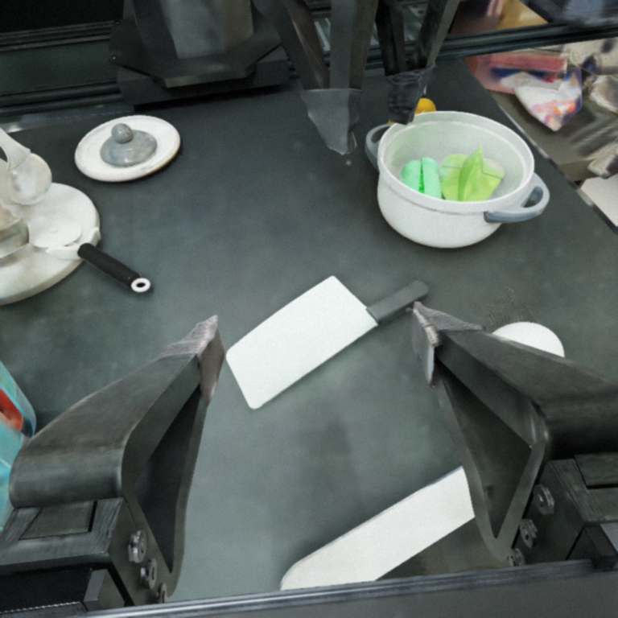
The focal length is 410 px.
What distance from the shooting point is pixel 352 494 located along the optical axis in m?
0.231

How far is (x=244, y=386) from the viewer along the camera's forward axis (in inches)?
10.53

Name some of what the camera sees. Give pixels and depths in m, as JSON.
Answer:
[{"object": "toy cleaver", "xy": [326, 307], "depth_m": 0.292}, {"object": "toy pizza cutter", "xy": [70, 231], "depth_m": 0.338}, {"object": "toy lid", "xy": [128, 142], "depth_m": 0.402}, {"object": "toy ladle", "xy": [21, 187], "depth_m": 0.308}]

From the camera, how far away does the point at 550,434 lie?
74mm

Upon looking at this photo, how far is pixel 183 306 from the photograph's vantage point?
1.013 feet

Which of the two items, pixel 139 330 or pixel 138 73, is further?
pixel 138 73

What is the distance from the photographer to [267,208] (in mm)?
369

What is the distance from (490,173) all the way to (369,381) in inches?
8.05

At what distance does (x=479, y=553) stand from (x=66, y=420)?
0.185 metres

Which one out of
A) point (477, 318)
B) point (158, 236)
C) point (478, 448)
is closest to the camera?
point (478, 448)

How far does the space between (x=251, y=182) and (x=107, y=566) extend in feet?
1.189

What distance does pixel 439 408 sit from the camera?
25.8 centimetres

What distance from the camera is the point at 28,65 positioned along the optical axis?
0.542 meters

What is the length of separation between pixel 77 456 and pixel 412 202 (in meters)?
0.277

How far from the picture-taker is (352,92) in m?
0.178

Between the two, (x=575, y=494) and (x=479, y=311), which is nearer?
(x=575, y=494)

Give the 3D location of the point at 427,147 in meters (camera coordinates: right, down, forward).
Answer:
(0.108, -0.146, 0.368)

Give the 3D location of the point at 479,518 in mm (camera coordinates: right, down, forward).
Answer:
(46, 56, 109)
